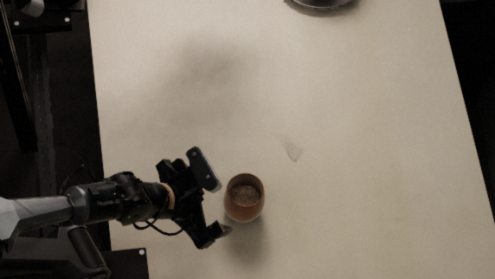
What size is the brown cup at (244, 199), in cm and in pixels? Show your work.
Actual span: about 8.5 cm
Opposite edges: (244, 173), (244, 221)
Apparent span = 221 - 173 = 48 px
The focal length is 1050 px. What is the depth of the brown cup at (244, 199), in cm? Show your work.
Distance from the camera = focal length * actual span / apparent span = 1050 * 8.5 / 48 = 185.9 cm
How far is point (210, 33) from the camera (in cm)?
203.0
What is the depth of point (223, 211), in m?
1.89
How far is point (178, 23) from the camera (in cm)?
203.2
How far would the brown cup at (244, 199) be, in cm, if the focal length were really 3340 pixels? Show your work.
Distance from the camera = focal length * actual span / apparent span = 3340 * 8.5 / 48 = 591.5 cm
